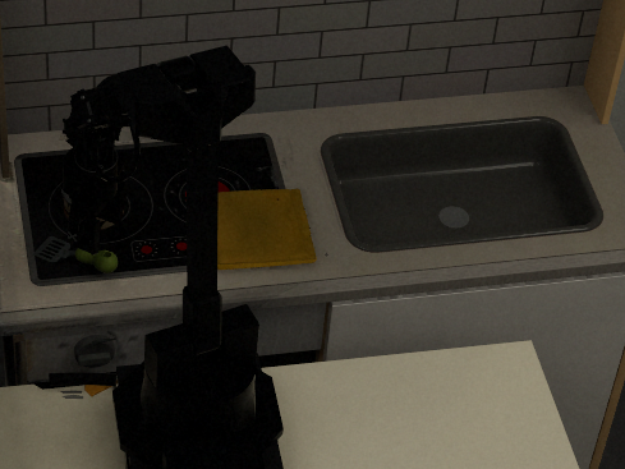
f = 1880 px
The yellow cloth near (251, 217) to the spatula near (102, 260), how far? [m] Use a full sentence. -> The Euclidean distance from the yellow cloth near (251, 217) to the spatula near (102, 260) measures 0.18 m.
is the spot at pixel (97, 31) further away than 1 m from cam
True or false? -> true
Determine whether the yellow cloth near (251, 217) is positioned at a distance of less than 1 m from the camera. True or false? -> false
